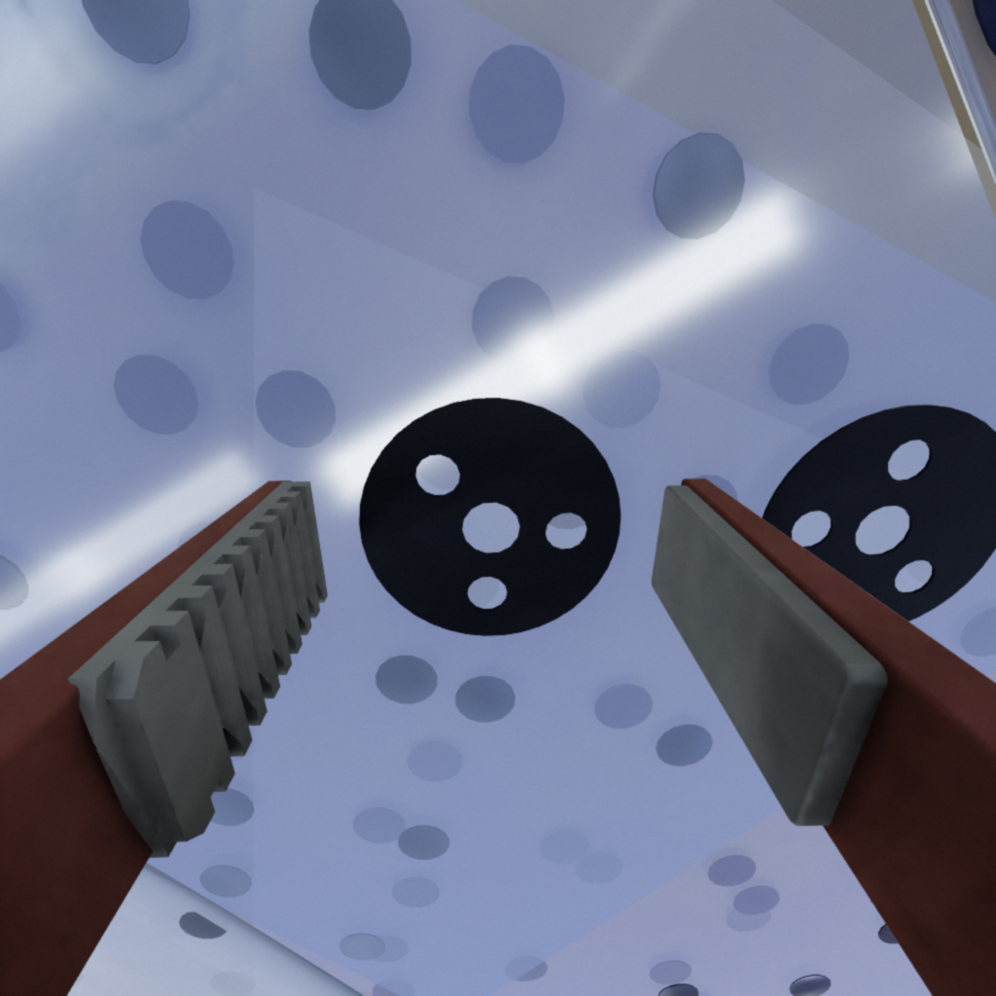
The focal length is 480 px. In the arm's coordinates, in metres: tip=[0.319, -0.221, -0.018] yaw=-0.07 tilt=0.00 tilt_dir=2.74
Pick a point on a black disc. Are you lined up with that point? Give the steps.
Black disc: at (529, 550)
Where the gripper would land: (489, 512)
Error right in the image ≈ 0.008 m
Error up in the image ≈ -0.007 m
Image right, in the arm's axes = (cos(yaw), sin(yaw)) = (cos(-0.07), sin(-0.07)) = (0.998, -0.070)
Image up, in the arm's axes = (-sin(yaw), cos(yaw)) = (0.070, 0.998)
Move = error right × image right + error up × image up = 0.008 × (0.998, -0.070) + (-0.007) × (0.070, 0.998) = (0.007, -0.008) m
Goal = tip + move = (0.319, -0.221) + (0.007, -0.008) = (0.326, -0.229) m
Distance to move = √(0.007² + (-0.008)²) = 0.011 m
Lined up (within 0.02 m)? 0.011 < 0.02, so yes
